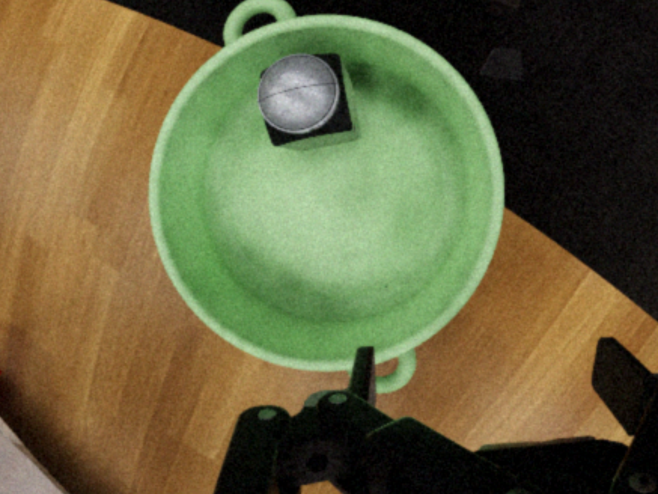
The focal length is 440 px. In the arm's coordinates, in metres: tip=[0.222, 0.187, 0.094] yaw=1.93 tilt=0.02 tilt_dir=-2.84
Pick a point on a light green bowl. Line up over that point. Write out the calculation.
Light green bowl: pixel (283, 240)
Spot straight below the gripper: (459, 296)
Offset right in the image ≈ -0.095 m
Offset up in the image ≈ 0.035 m
Image right, in the arm's axes = (cos(yaw), sin(yaw)) = (cos(1.93), sin(1.93)) = (-0.352, 0.936)
Image up, in the arm's axes = (-sin(yaw), cos(yaw)) = (-0.936, -0.352)
Move = offset right · image right + offset up · image up = -0.095 · (-0.352, 0.936) + 0.035 · (-0.936, -0.352) = (0.001, -0.101) m
Target = tip + move = (0.222, 0.187) + (0.001, -0.101) = (0.223, 0.086) m
Length of the move = √(0.001² + (-0.101)²) = 0.101 m
Lined up already (within 0.02 m)? 0.101 ≥ 0.02, so no
